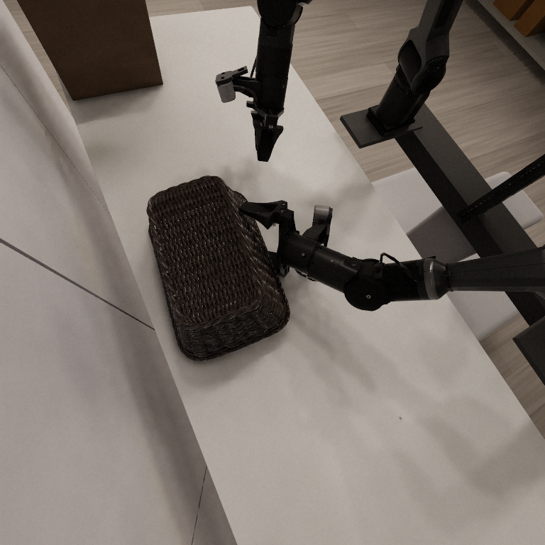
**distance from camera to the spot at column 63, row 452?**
about 239 millimeters

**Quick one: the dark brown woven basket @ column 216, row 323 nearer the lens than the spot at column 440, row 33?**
yes

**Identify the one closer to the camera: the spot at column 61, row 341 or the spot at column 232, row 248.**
the spot at column 61, row 341

